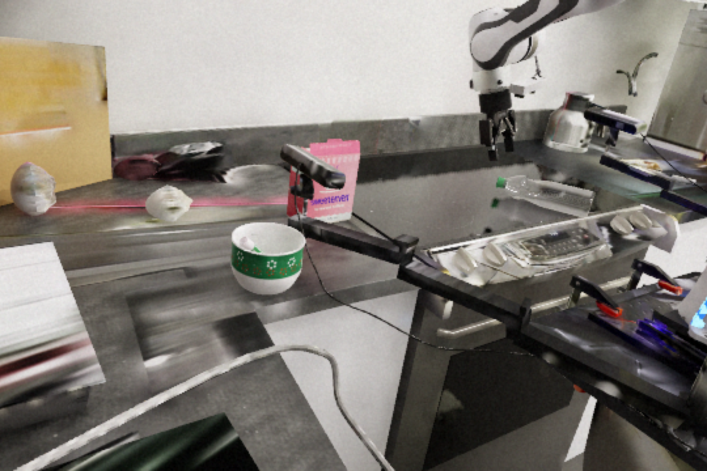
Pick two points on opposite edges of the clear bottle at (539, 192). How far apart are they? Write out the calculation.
True span: about 21.3 cm
Endpoints: (502, 183), (591, 205)
Apparent span = sqrt((591 - 502)^2 + (205 - 183)^2) = 92 px
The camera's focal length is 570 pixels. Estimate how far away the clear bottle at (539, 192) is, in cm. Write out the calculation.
Distance = focal length * true span / apparent span = 570 * 21.3 / 92 = 132.0 cm
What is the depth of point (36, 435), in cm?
63.3
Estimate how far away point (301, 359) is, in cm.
104.0
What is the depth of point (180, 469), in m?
0.453
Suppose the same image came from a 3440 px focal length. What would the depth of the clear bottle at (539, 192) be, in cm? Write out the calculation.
Distance = focal length * true span / apparent span = 3440 * 21.3 / 92 = 796.4 cm
